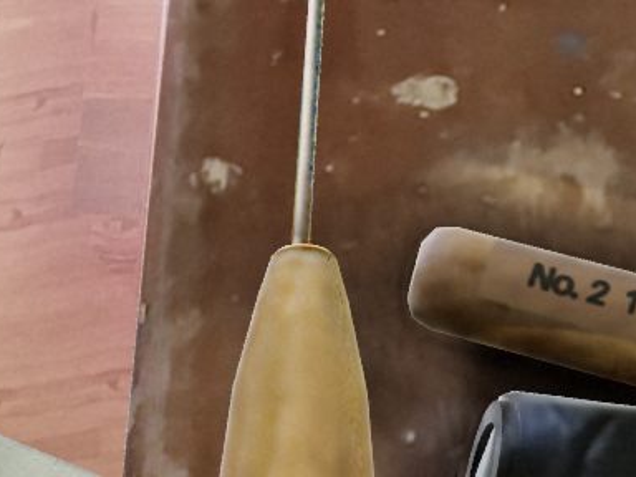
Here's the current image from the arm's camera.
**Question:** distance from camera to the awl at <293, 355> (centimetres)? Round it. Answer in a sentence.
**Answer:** Looking through the camera, the awl at <293, 355> is about 11 cm away.

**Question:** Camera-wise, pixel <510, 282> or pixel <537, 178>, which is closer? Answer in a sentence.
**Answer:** Between pixel <510, 282> and pixel <537, 178>, the one more in the foreground is pixel <510, 282>.

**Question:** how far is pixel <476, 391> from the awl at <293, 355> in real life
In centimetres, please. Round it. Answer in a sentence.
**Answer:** Pixel <476, 391> lies at a distance from the awl at <293, 355> of about 8 cm.

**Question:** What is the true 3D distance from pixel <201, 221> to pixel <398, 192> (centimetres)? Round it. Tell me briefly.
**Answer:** distance from pixel <201, 221> to pixel <398, 192> is roughly 4 cm

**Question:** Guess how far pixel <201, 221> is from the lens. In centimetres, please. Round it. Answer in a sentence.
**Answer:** As far as I can tell, pixel <201, 221> is 19 cm from the camera.

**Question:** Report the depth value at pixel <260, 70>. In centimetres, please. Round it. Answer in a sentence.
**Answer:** Seen from the camera, pixel <260, 70> lies at a depth of 21 cm.

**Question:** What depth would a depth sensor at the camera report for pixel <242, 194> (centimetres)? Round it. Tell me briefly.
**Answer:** The z-distance from the camera to pixel <242, 194> is 20 cm.

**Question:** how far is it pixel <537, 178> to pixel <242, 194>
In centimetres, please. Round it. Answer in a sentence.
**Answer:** The actual distance between pixel <537, 178> and pixel <242, 194> is close to 6 cm.

